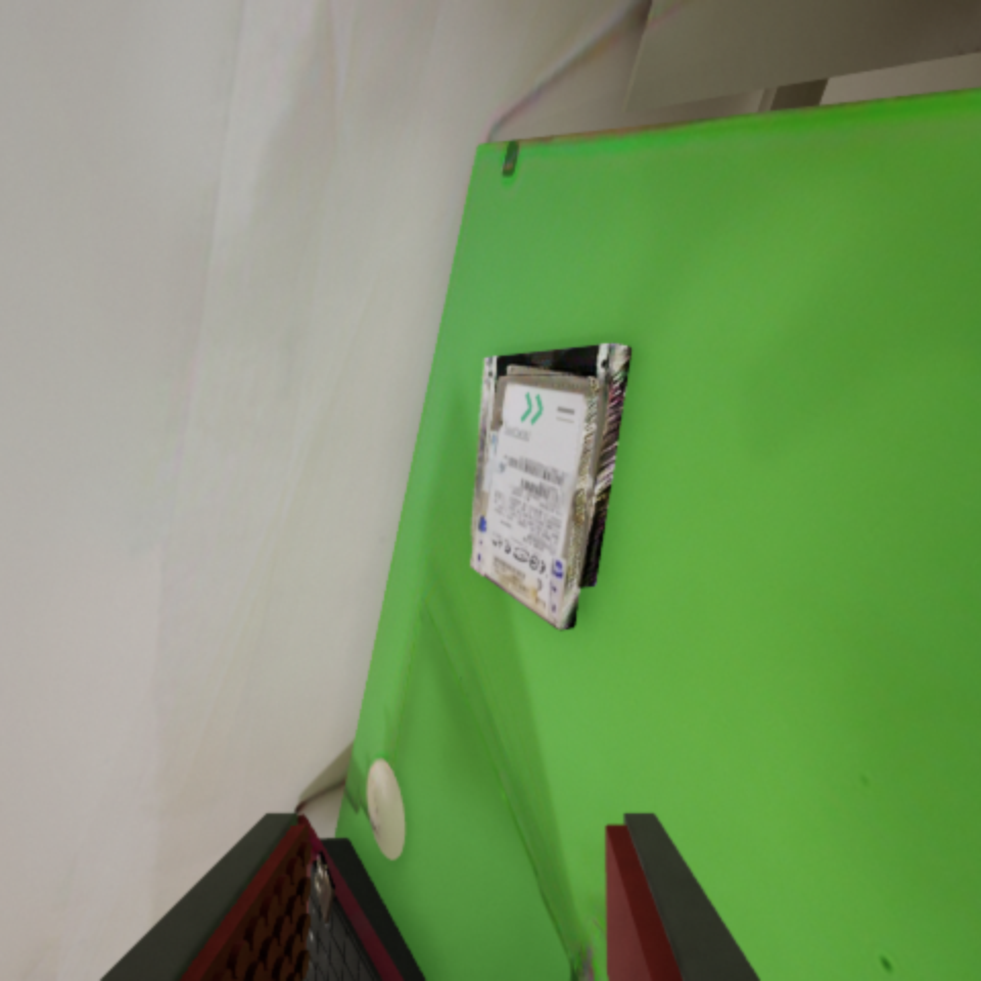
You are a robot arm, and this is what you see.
To land the fingertips on the silver hard drive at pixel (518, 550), translate the gripper 1 centimetre to the right, 4 centimetres up and 16 centimetres forward.
Counting only the direction the gripper points, pixel (321, 871) is ahead of the jaw tips by 26 centimetres.
Pixel (558, 616) sits 14 centimetres from the gripper's fingertips.
Only counting the approach direction, pixel (534, 395) is forward of the fingertip plane by 15 centimetres.
To aim directly at pixel (534, 395), the end effector must shift, in its own camera frame, up.
The left/right gap between the gripper fingers and pixel (321, 871) measures 11 centimetres to the left.
